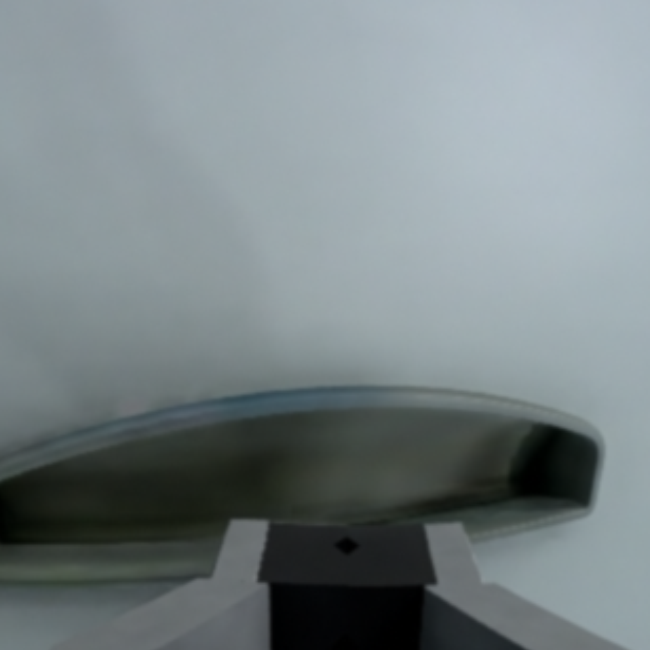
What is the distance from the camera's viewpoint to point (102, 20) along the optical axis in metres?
0.081

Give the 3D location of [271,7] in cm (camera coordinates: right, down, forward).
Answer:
(-0.7, -4.3, 8.7)

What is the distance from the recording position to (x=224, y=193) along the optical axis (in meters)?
0.092

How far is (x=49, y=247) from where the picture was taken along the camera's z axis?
0.087 m

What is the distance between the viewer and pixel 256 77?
8.9 centimetres

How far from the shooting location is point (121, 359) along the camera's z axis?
9.4cm

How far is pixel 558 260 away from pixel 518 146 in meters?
0.021

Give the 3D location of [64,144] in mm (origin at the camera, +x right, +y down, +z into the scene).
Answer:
(-34, -23, 84)

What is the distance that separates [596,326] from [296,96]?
0.066 metres

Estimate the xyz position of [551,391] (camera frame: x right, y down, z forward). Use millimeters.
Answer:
(39, 12, 117)

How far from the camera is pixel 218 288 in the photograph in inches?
3.75

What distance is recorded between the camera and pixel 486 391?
0.113 metres

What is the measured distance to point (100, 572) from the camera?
3.94 inches

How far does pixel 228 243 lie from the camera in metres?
0.094
